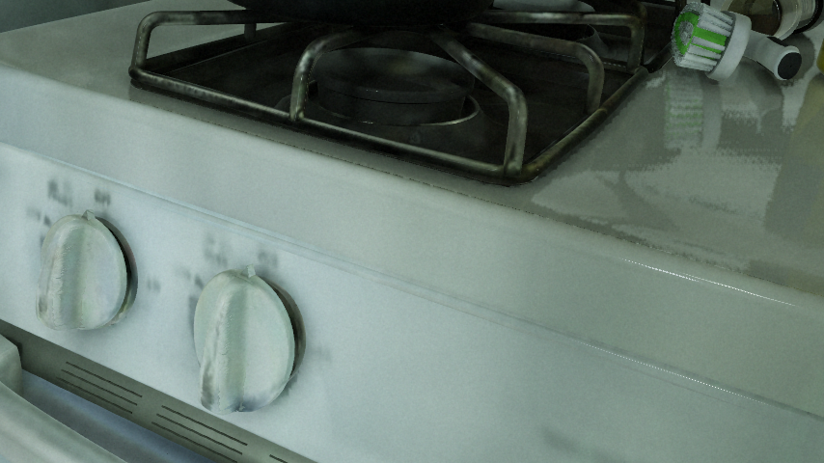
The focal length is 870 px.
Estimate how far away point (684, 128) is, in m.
0.430
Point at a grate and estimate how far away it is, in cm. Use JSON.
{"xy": [480, 35], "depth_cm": 44.3}
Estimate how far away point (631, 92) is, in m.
0.469
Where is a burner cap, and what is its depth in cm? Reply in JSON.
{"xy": [419, 86], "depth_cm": 44.0}
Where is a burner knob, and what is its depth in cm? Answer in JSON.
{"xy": [251, 368], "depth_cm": 35.0}
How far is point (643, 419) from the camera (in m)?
0.294
